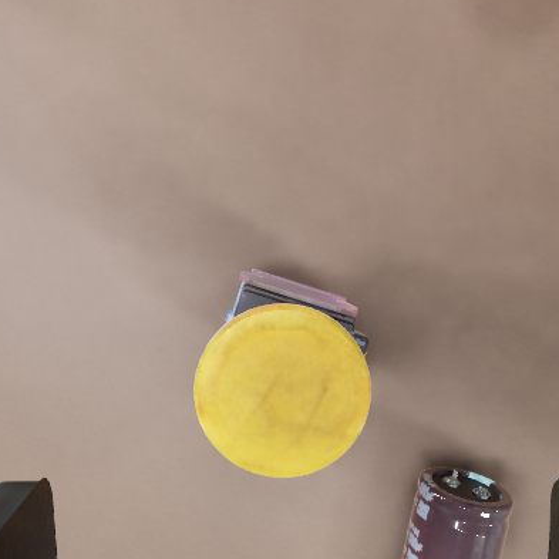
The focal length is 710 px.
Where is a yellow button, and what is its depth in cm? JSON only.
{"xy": [276, 369], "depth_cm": 14.9}
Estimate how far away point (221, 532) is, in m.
0.237
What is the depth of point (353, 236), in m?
0.225
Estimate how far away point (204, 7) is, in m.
0.215
